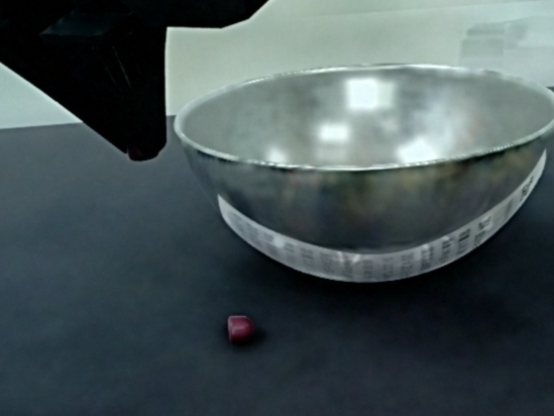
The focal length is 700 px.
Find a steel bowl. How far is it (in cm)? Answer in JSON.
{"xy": [405, 177], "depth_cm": 29.6}
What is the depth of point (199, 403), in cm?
30.4
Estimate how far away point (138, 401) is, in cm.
30.8
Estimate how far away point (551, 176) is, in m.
0.526
